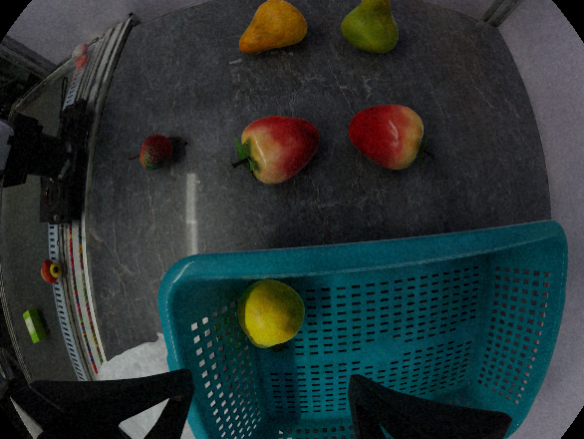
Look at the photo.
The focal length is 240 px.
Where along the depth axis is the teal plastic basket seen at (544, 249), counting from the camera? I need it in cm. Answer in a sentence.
The estimated depth of the teal plastic basket seen at (544, 249) from the camera is 13.3 centimeters.
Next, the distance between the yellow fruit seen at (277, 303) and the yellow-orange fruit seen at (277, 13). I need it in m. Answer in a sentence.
A string stretched from the yellow fruit seen at (277, 303) to the yellow-orange fruit seen at (277, 13) would measure 0.285 meters.
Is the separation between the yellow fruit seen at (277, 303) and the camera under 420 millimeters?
Yes.
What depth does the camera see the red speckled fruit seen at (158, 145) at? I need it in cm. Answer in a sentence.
The distance between the lens and the red speckled fruit seen at (158, 145) is 21.3 centimeters.
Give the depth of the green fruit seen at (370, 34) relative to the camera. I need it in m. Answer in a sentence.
Along the camera's viewing axis, the green fruit seen at (370, 34) is 0.199 meters out.
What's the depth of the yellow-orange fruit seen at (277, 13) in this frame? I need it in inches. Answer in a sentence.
The yellow-orange fruit seen at (277, 13) has a depth from the camera of 7.3 inches.
